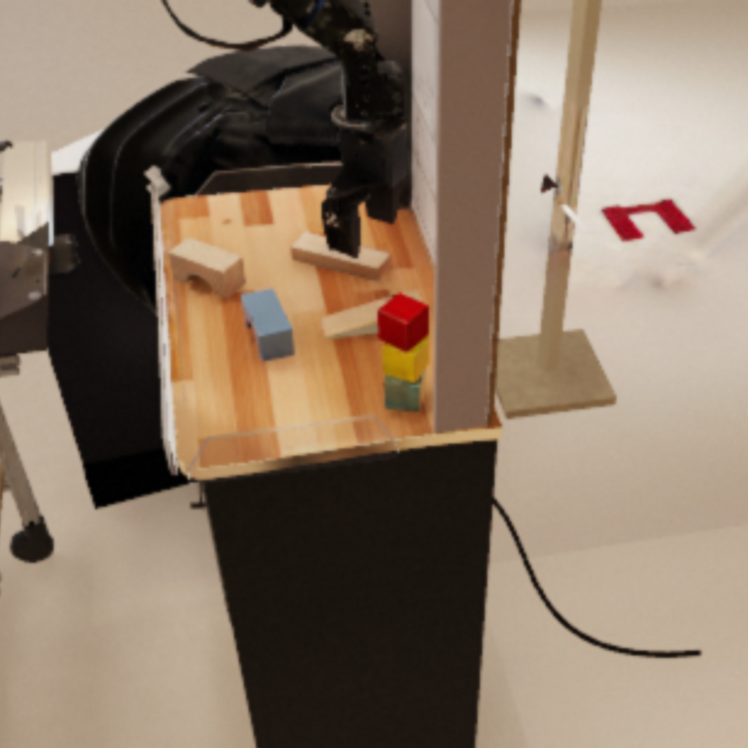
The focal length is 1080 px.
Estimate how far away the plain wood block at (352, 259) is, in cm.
105.8
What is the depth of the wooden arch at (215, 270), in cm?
94.8
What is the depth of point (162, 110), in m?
1.201
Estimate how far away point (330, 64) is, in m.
1.320
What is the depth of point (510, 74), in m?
0.659
